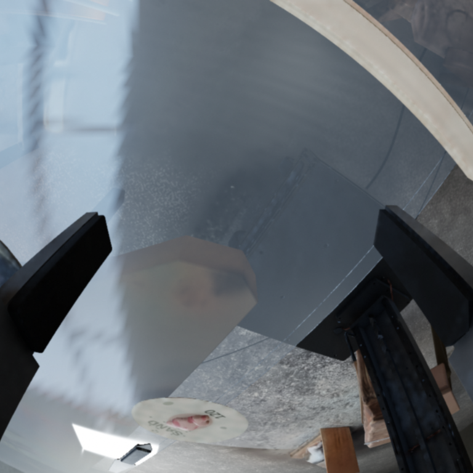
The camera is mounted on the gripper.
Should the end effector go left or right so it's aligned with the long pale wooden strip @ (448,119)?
Right.
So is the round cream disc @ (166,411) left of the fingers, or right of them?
Left.
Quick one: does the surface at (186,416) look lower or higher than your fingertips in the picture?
Lower.
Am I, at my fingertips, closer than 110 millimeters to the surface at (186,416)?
No.
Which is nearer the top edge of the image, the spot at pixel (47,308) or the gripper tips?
The gripper tips.
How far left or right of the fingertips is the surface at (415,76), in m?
Right by 0.058 meters.
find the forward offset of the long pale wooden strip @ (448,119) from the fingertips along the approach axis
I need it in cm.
About 1.6 centimeters.
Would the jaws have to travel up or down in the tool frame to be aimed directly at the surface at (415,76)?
Up.
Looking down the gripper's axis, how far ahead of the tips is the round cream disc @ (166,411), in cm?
About 3.4 centimeters.
